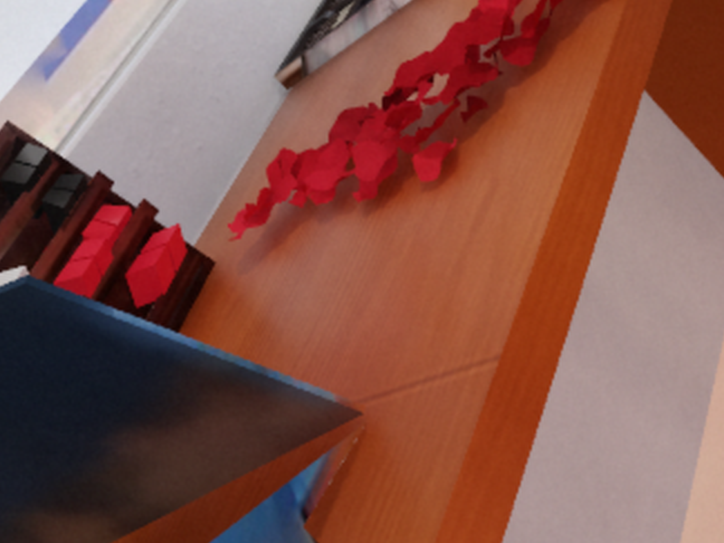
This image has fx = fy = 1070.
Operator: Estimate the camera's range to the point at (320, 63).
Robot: 41.8 inches
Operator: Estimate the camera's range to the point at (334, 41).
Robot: 40.7 inches
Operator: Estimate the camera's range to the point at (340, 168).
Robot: 28.9 inches
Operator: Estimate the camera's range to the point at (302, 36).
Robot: 44.3 inches
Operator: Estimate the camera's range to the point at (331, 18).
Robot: 43.1 inches
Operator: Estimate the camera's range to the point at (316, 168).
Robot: 30.3 inches
